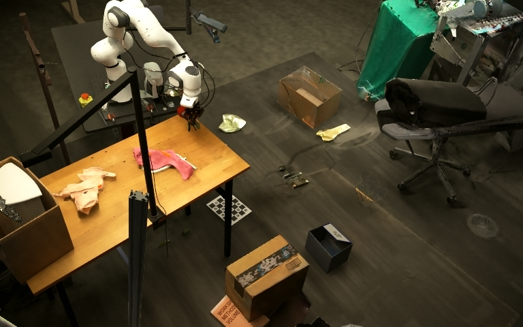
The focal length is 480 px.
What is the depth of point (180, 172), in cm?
255.3
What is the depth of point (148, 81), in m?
2.840
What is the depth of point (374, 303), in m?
3.092
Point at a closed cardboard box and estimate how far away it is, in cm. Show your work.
Pixel: (255, 279)
Endpoints: (230, 299), (300, 255)
Apparent size = sqrt((300 - 230)**2 + (299 - 255)**2) = 83 px
Real size ~ 41.3 cm
Distance from the camera = focal length * real size / apparent size = 480 * 41.3 / 83 = 238.8 cm
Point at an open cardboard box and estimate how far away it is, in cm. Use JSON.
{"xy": [43, 232], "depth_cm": 199.3}
